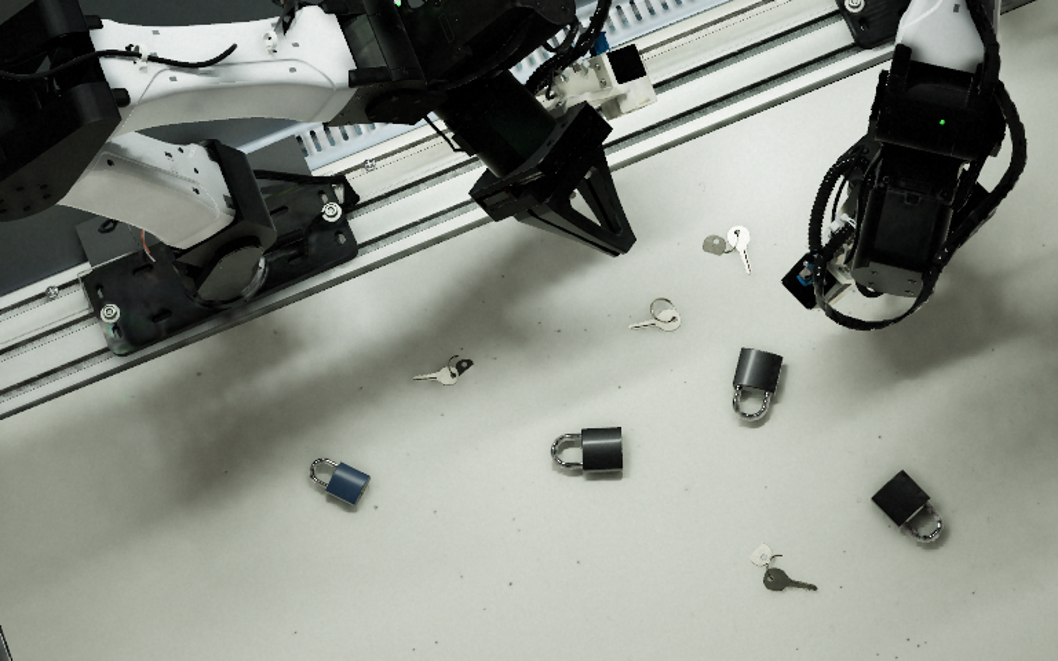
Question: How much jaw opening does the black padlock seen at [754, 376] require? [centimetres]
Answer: 3 centimeters.

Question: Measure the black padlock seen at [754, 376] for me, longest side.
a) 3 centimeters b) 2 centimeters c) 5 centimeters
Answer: c) 5 centimeters

